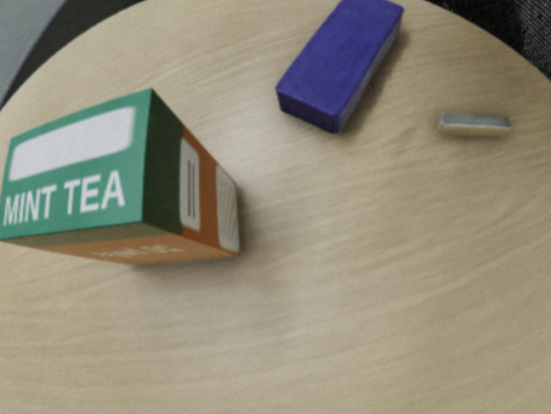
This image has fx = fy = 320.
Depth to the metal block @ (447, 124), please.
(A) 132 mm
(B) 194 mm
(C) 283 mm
B
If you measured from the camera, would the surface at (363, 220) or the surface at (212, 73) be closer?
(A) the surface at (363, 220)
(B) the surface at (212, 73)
A
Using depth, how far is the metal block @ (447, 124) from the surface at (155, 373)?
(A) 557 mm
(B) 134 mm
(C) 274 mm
C
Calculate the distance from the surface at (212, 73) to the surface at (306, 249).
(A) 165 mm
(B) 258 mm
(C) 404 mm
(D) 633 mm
A
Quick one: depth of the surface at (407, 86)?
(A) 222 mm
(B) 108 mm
A
